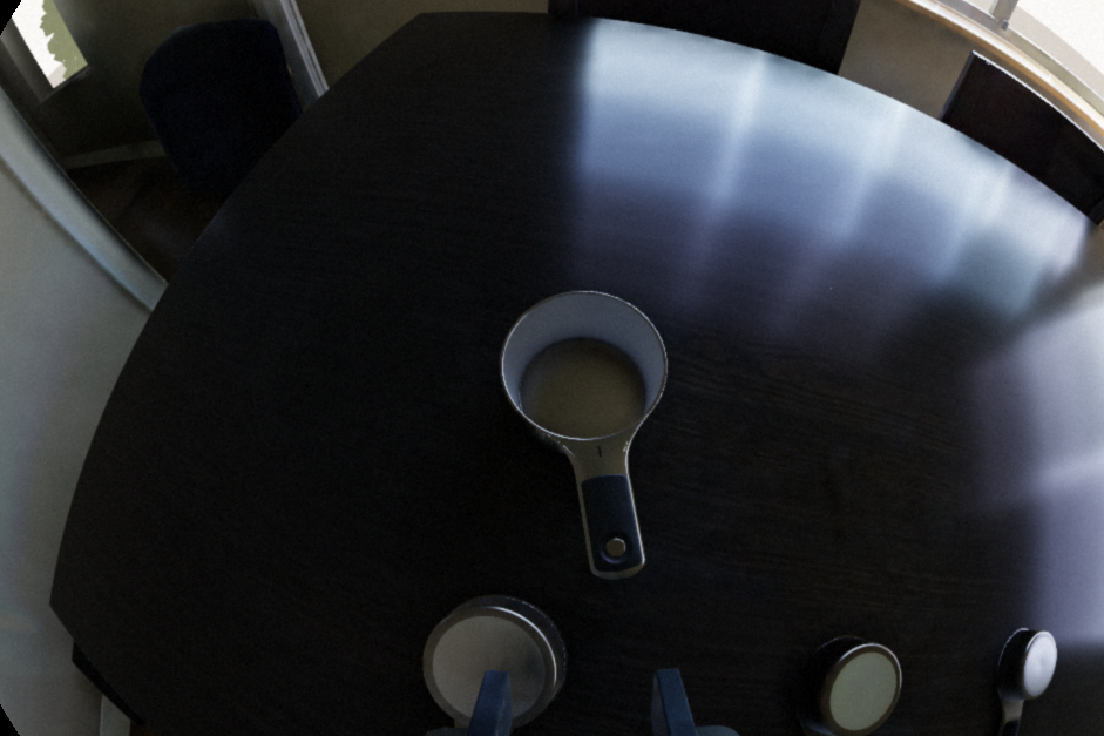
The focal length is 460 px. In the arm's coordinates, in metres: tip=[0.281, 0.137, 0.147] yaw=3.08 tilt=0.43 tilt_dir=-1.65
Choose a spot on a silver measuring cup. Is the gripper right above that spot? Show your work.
Silver measuring cup: pixel (837, 694)
Spot straight below the gripper: (578, 645)
Error right in the picture ≈ 0.137 m
Error up in the picture ≈ -0.039 m
Picture right, in the arm's axes = (cos(yaw), sin(yaw)) = (cos(3.08), sin(3.08)) = (-0.998, 0.062)
Picture up, in the arm's axes = (-sin(yaw), cos(yaw)) = (-0.062, -0.998)
Move = error right × picture right + error up × picture up = 0.137 × (-0.998, 0.062) + (-0.039) × (-0.062, -0.998) = (-0.134, 0.047) m
Goal = tip + move = (0.281, 0.137) + (-0.134, 0.047) = (0.147, 0.184) m
Length of the move = √((-0.134)² + 0.047²) = 0.142 m
Lined up (within 0.02 m)? 0.142 ≥ 0.02, so no
